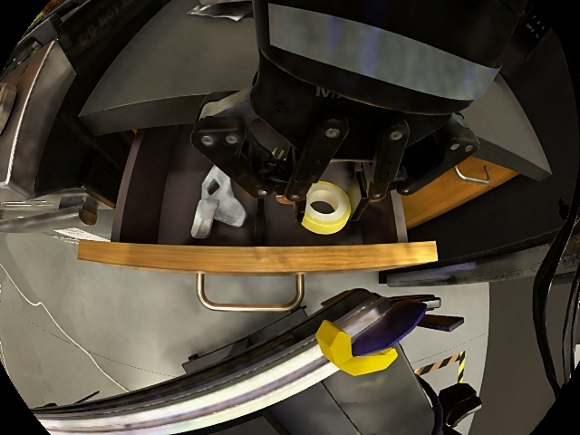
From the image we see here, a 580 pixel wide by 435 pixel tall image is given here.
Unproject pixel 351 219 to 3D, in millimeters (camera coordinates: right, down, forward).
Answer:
(46, 2, 165)

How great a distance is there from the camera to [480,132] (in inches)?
6.91

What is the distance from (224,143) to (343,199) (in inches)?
4.23

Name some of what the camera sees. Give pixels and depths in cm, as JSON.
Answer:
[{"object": "white plastic clip", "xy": [214, 206], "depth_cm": 24.6}]

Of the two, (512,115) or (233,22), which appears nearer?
(233,22)

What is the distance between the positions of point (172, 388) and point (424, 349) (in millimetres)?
1254

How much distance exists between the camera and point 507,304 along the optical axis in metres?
1.002

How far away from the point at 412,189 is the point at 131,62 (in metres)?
0.294

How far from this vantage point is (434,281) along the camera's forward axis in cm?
58.1

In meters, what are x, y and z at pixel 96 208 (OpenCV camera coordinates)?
(-0.240, -0.011, 0.204)

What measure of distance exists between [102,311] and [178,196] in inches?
43.28

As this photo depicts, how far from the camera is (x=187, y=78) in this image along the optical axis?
151mm

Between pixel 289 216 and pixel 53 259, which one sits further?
pixel 53 259

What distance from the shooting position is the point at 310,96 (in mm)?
65

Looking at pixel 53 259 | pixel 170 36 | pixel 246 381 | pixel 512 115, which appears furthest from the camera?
pixel 53 259

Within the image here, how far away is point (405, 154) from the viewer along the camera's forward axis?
0.123m

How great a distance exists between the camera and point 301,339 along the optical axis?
157mm

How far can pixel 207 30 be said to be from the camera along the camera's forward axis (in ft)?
0.586
